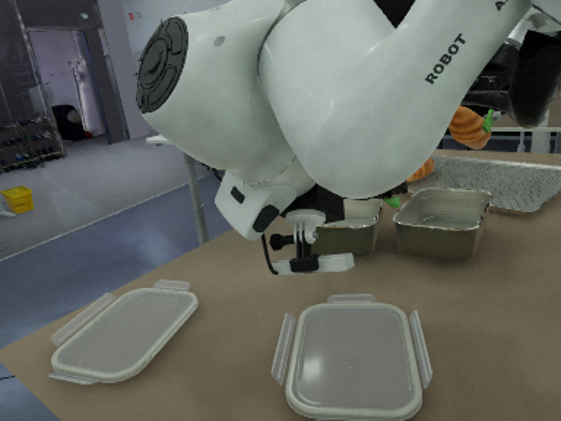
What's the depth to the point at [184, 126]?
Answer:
Seen from the camera, the point at [184, 126] lies at a depth of 296mm.
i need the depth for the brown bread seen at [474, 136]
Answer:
From the lens, the brown bread seen at [474, 136] is about 830mm away.
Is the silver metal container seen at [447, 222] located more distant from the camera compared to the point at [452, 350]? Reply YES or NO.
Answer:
YES
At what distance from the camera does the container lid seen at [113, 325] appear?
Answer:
From the look of it, the container lid seen at [113, 325] is 589mm from the camera.
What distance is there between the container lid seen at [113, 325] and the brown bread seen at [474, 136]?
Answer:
The Euclidean distance from the container lid seen at [113, 325] to the brown bread seen at [474, 136] measures 705mm.
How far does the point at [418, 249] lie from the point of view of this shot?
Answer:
Along the camera's viewing axis, the point at [418, 249] is 691mm out.
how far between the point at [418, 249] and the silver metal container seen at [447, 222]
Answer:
The Euclidean distance from the point at [418, 249] to the silver metal container seen at [447, 222] measures 155mm.
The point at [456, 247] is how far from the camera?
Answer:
The estimated depth of the point at [456, 247] from the camera is 658mm.
